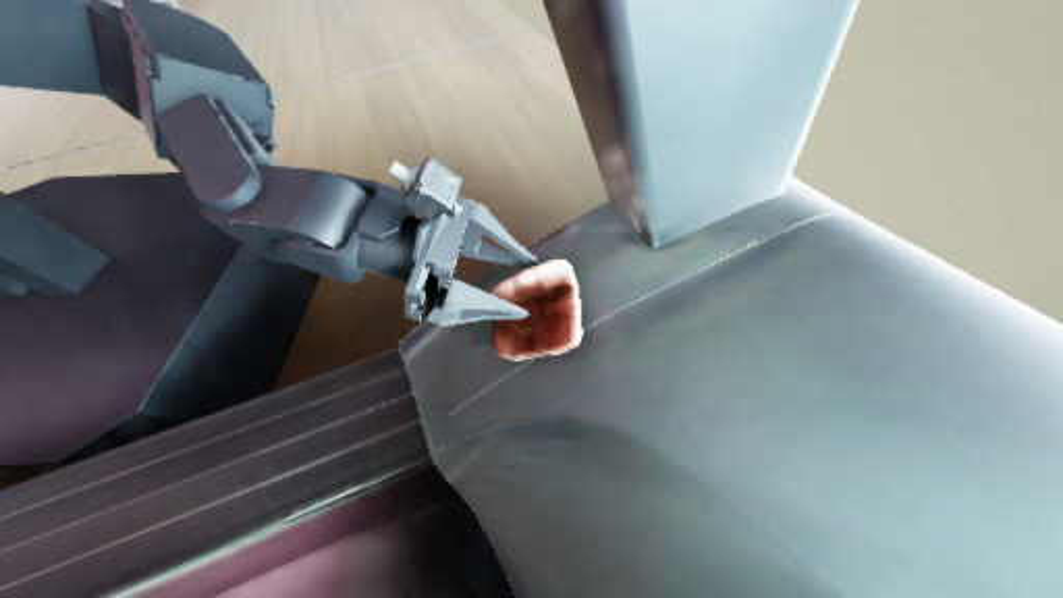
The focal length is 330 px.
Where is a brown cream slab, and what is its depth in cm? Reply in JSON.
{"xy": [547, 281], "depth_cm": 31.2}
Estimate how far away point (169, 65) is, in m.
0.275
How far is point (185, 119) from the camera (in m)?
0.278
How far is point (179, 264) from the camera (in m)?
0.586
